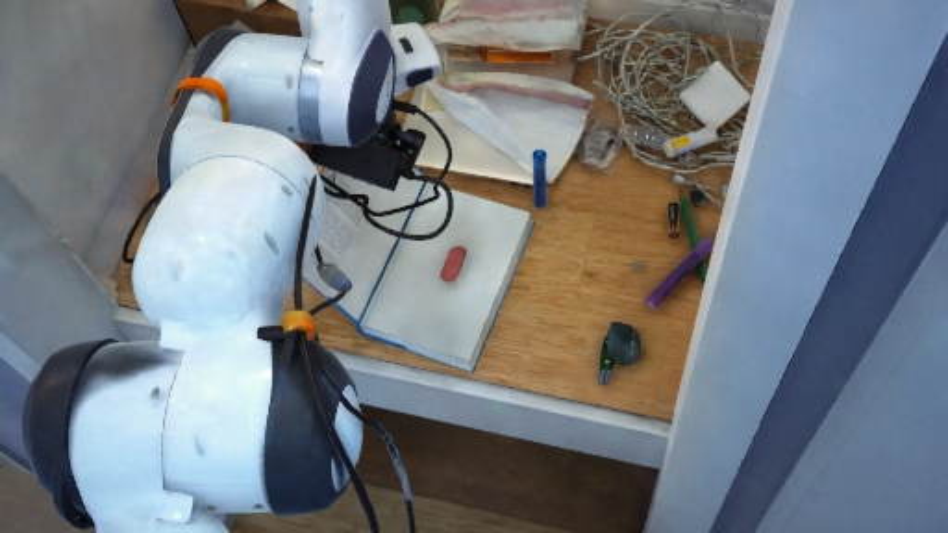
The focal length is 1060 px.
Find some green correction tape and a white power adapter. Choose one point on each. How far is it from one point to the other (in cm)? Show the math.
Green correction tape: pixel (617, 339), depth: about 133.2 cm
White power adapter: pixel (715, 91), depth: about 145.7 cm
Difference in the image plane: about 36.4 cm
Depth difference = 145.7 - 133.2 = 12.5 cm
Total distance = sqrt(difference in the image plane^2 + depth difference^2) = sqrt(36.4^2 + 12.5^2) = 38.5 cm
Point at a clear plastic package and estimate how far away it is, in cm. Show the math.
Position in the image: (604, 143)
Edges: (579, 137), (615, 155)
Size in the image = sqrt((615 - 579)^2 + (155 - 137)^2) = 40 px
True size: about 5.6 cm
Distance from the camera = focal length * true size / size in the image = 1060 * 5.6 / 40 = 148.4 cm
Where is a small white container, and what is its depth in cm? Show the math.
Position in the image: (674, 148)
Edges: (664, 151), (707, 135)
Size in the image = sqrt((707 - 664)^2 + (151 - 135)^2) = 46 px
True size: about 6.1 cm
Distance from the camera = focal length * true size / size in the image = 1060 * 6.1 / 46 = 140.6 cm
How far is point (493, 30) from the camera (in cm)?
152.9
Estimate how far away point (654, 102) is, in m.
1.513
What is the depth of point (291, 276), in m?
0.722
